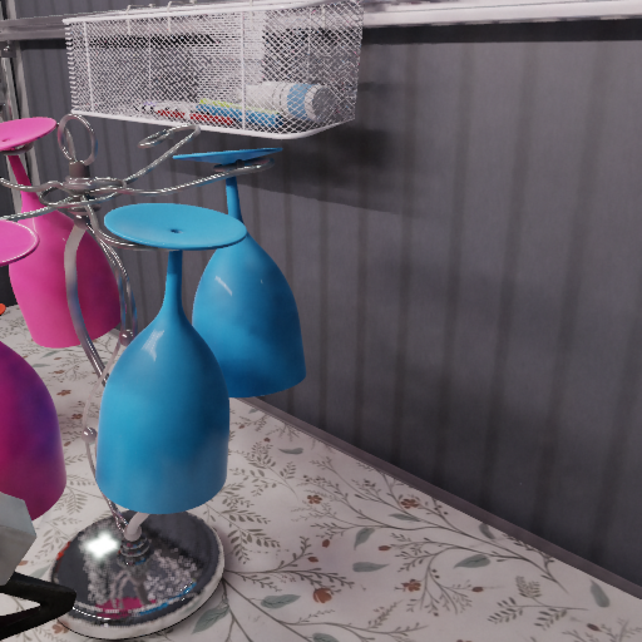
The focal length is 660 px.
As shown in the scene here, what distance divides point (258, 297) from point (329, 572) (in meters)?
0.258

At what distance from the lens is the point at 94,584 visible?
52.1 cm

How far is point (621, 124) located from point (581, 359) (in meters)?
0.191

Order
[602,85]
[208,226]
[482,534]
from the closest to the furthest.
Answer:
[208,226] → [602,85] → [482,534]

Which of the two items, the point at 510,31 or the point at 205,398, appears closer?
the point at 205,398

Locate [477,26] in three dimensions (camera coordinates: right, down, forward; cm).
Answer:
(12.8, -24.0, 54.1)

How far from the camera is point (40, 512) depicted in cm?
40.1

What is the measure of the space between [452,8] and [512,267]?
218mm

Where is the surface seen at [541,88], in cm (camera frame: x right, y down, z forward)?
(17.2, -18.2, 51.9)

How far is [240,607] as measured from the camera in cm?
52.6

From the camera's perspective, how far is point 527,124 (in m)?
0.535

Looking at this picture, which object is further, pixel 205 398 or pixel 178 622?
pixel 178 622

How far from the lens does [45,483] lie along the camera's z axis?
0.398m

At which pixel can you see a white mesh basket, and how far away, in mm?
[242, 21], 548 mm

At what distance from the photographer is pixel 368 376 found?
74.4 cm

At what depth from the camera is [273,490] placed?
26.39 inches

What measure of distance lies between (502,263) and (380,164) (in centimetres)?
15.9

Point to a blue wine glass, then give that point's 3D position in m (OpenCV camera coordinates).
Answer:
(139, 470), at (-0.104, 0.086, 0.379)

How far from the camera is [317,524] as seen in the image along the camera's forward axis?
62.0cm
